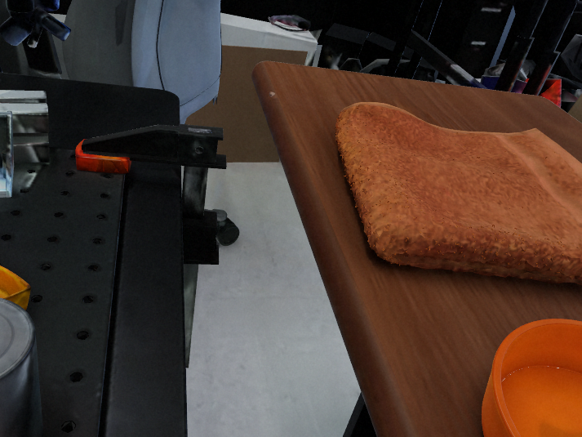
Operator: Camera-wise, the black orange clamp at <197, 155> or point <539, 314>, which is closer?
Robot: Point <539, 314>.
Operator: distance camera the orange folded towel at <520, 211>
Robot: 348 mm.
Operator: Kindly provide the distance between the orange folded towel at <520, 211> and the black orange clamp at <197, 155>.
Robot: 221 mm.
Operator: What depth does the camera see point <321, 94> at?
Robot: 511 mm.
Operator: Please report the distance between the lens and point <95, 132>.
Robot: 461 mm.
Operator: Which is farther out, point <446, 89> or point <341, 124>?
Robot: Point <446, 89>.
